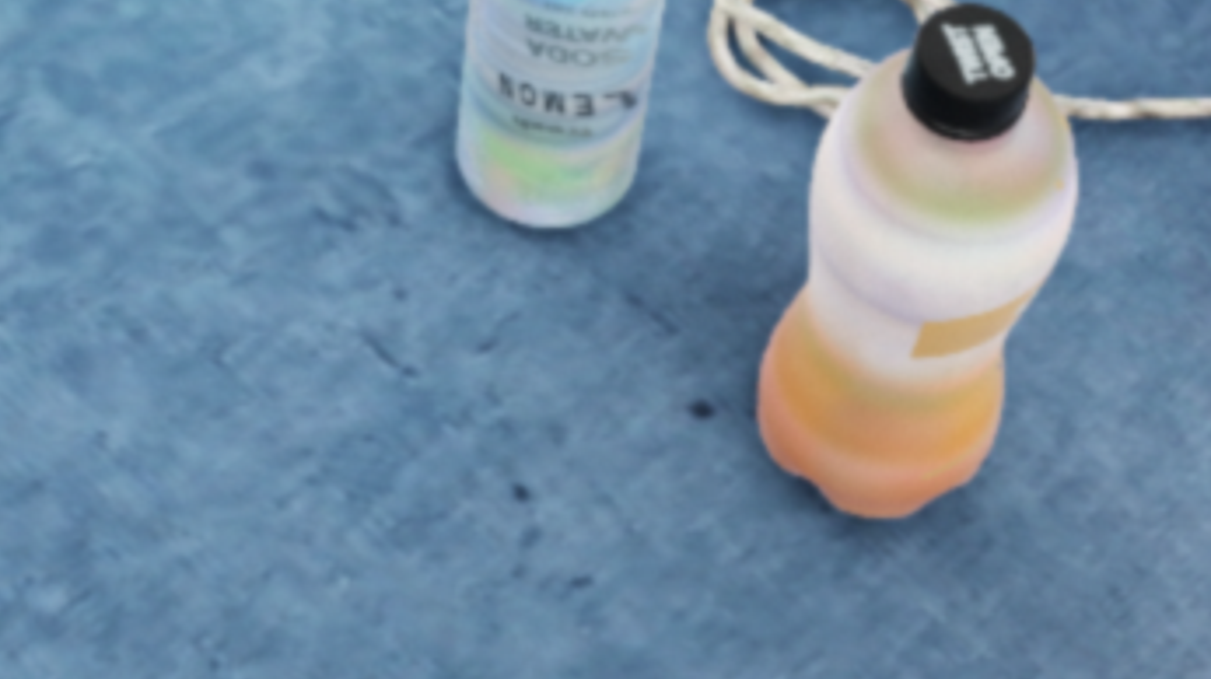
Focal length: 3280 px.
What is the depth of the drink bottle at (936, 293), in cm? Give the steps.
Real size ≈ 5.8 cm
Edges: (812, 261), (1017, 315)
Size in pixels = √((1017 − 812)² + (315 − 261)²) = 212 px
Depth = focal length × real size ÷ size in pixels = 3280 × 5.8 ÷ 212 = 89.7 cm
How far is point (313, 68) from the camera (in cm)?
103.6
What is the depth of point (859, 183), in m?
0.846
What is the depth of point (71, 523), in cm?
95.1
